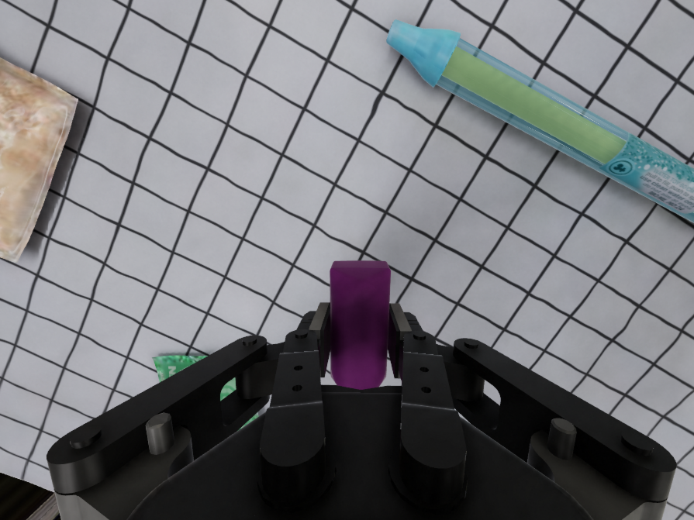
Which is at less depth: the blue toy near (512, 98) or the purple toy block near (365, 332)? -> the purple toy block
Can you tell how far the surface at (189, 406) is from the camera? -> 79 mm
How far does the surface at (487, 470) lie from the point of view of this shot? -> 55 mm
Estimate the real-world distance between the blue toy near (512, 98) and the surface at (189, 406). -> 237 mm
